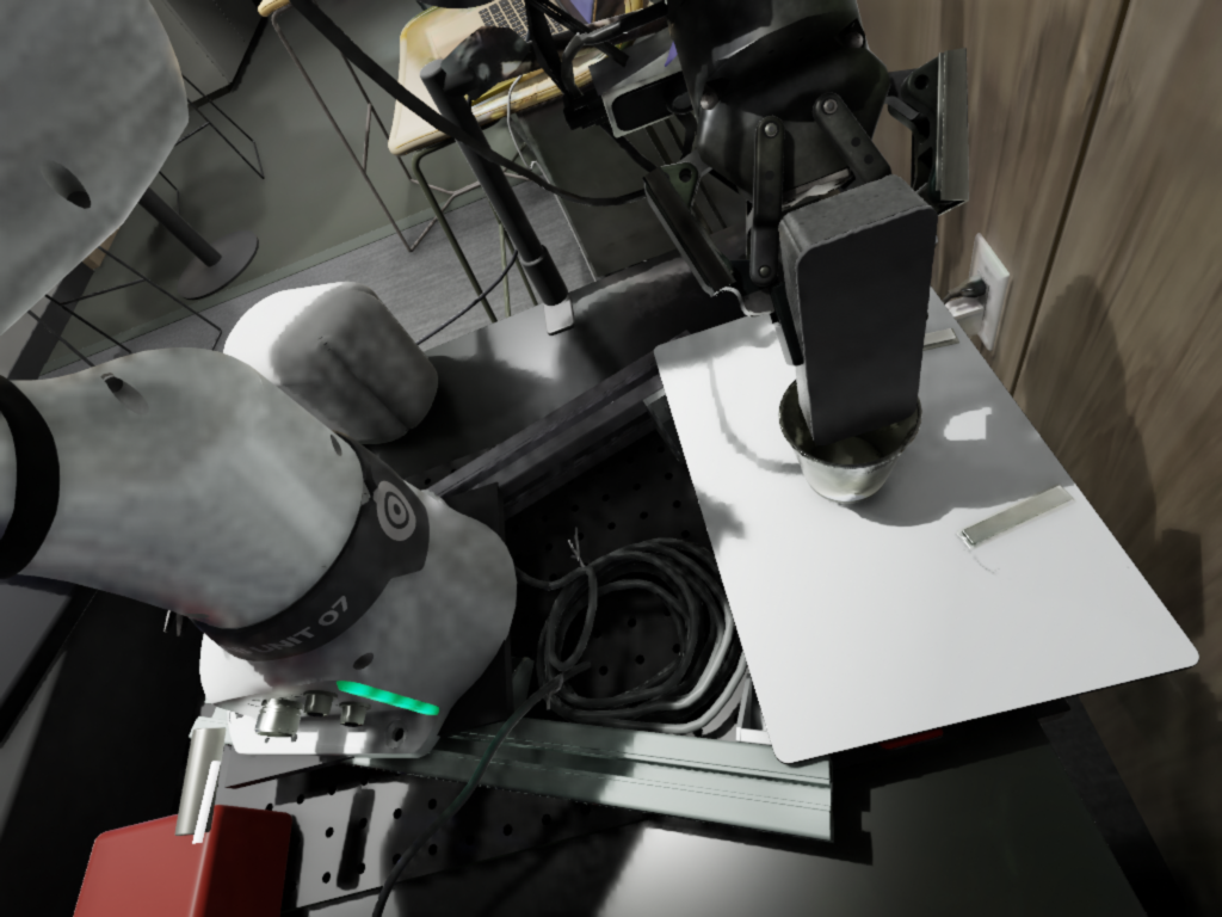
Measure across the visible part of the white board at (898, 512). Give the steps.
Actual size ≈ 20.0 cm
Endpoints: (718, 567), (1060, 464)
Size in the image = √((1060 - 718)² + (567 - 464)²) = 357 px
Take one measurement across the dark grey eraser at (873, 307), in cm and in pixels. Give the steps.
Actual size ≈ 5.6 cm
Endpoints: (792, 317), (928, 301)
Size in the image = √((928 - 792)² + (317 - 301)²) = 137 px
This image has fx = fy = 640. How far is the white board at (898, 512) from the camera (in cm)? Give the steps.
Depth = focal length × actual size / size in the image = 640 × 20.0 / 357 = 35.9 cm
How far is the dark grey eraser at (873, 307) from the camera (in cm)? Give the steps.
Depth = focal length × actual size / size in the image = 640 × 5.6 / 137 = 26.2 cm
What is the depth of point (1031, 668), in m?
0.313
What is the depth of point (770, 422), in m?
0.430
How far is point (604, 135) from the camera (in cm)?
147.4
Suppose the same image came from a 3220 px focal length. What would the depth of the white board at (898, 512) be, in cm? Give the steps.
Depth = focal length × actual size / size in the image = 3220 × 20.0 / 357 = 180.4 cm
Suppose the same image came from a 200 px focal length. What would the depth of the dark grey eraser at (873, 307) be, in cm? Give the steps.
Depth = focal length × actual size / size in the image = 200 × 5.6 / 137 = 8.2 cm
